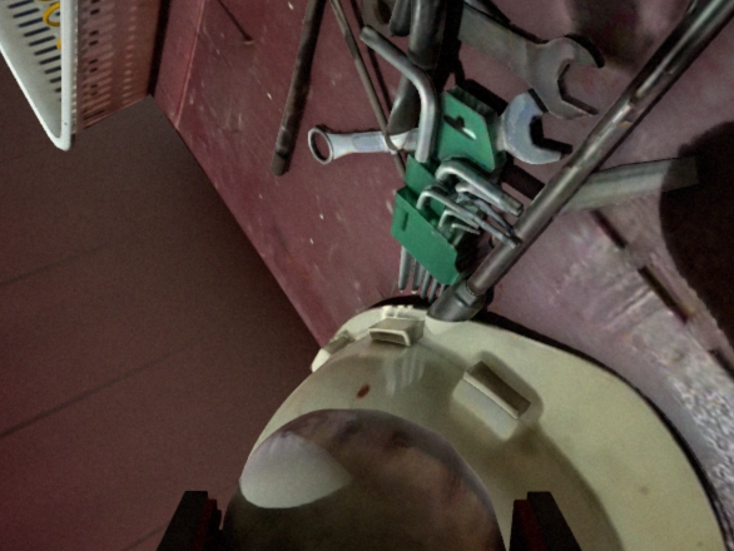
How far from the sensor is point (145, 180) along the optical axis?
1031 millimetres

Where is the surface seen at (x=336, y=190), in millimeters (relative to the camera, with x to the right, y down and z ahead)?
(-19, -52, 417)

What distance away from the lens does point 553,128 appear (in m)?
0.271

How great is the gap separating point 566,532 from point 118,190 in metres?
0.984

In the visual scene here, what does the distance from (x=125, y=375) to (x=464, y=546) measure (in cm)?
82.2

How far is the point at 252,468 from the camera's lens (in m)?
0.134

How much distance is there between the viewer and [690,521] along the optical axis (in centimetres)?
28.1

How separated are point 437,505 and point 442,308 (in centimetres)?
22.2

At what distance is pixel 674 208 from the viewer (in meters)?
0.243

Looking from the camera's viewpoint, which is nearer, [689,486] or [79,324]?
[689,486]

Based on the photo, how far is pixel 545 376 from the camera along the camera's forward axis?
310mm

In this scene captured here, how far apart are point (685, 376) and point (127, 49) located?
43.7 cm

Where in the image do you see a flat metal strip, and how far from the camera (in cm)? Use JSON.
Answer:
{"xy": [624, 188], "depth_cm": 25.3}

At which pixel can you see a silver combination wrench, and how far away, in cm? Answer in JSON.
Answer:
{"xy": [515, 119], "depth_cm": 27.4}

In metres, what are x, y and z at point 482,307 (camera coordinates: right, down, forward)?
(0.059, 0.016, 0.350)

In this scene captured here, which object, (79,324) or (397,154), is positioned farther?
(79,324)

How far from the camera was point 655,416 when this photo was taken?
0.927 ft

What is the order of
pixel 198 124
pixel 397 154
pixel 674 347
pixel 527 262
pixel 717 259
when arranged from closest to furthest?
1. pixel 717 259
2. pixel 674 347
3. pixel 527 262
4. pixel 397 154
5. pixel 198 124

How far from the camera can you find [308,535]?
0.119 meters
